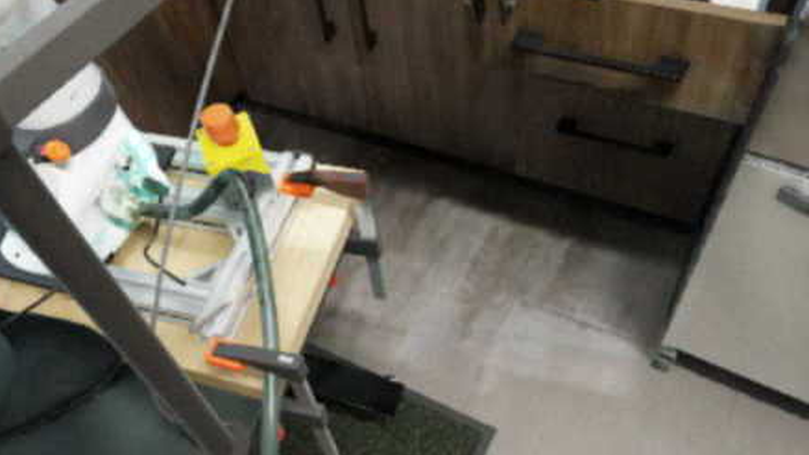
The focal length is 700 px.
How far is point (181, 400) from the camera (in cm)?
60.1
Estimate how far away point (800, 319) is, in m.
1.080
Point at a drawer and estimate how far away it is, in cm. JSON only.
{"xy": [608, 135], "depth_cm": 141.7}
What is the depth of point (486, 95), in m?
1.497
